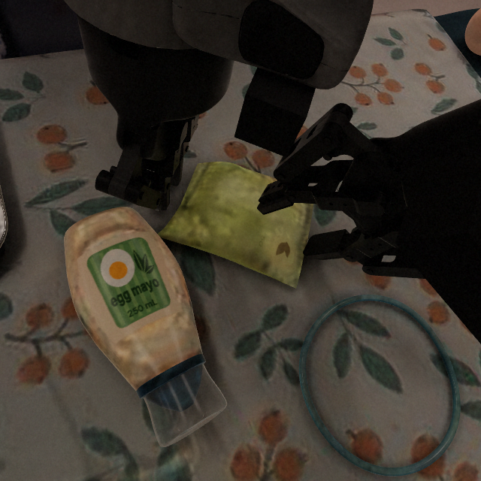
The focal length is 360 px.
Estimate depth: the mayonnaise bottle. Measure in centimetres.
23.4 centimetres
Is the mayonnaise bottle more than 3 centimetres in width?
yes
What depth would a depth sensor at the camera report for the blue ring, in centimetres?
25.9 centimetres
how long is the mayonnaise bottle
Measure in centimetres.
15.3 centimetres
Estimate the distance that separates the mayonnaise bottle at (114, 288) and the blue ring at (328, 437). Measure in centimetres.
18.1 centimetres
